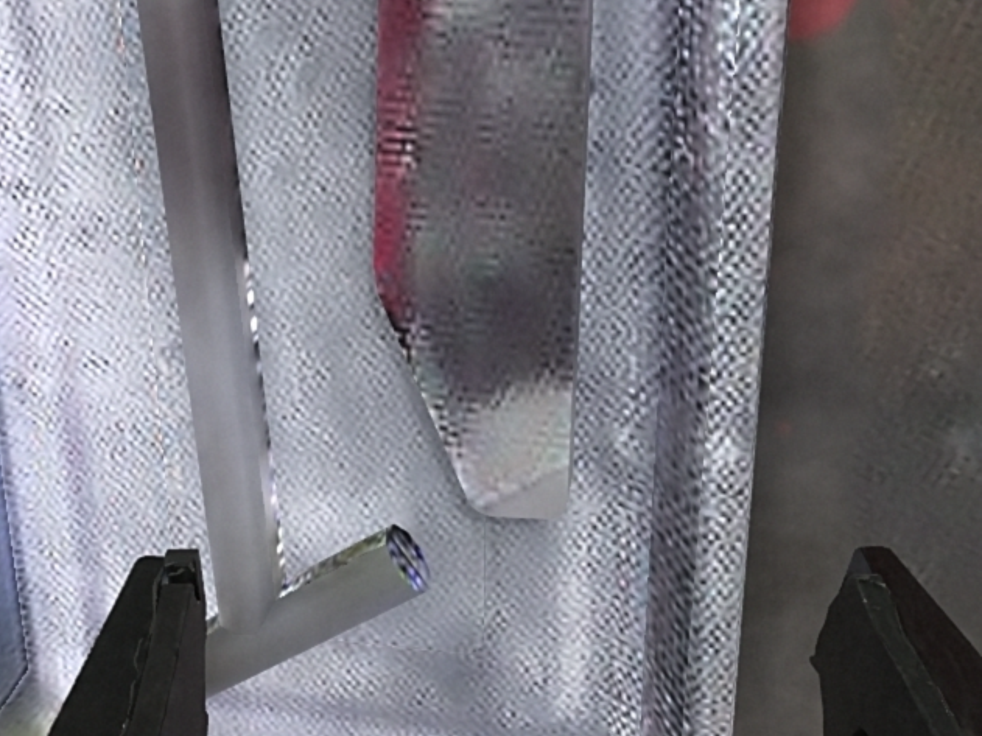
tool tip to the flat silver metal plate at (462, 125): 6.2in
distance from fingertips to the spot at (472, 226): 6.3in
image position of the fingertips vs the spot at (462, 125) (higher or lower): lower
